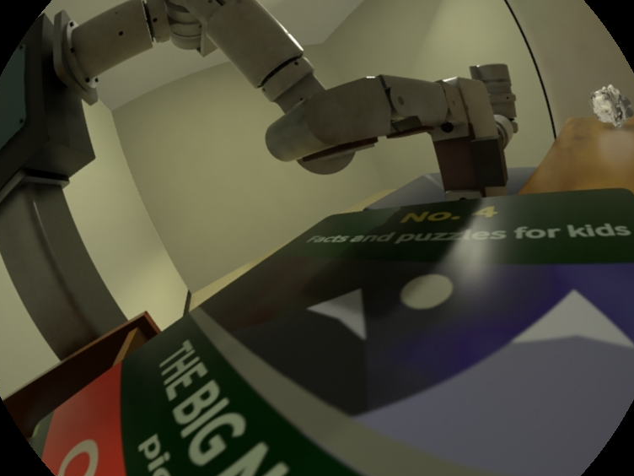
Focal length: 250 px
the surface at (310, 457) camera range ... 1 inch
camera depth of the surface at (243, 312) ... 3 inches
the surface at (454, 464) ↔ the surface at (362, 237) distance ... 4 inches
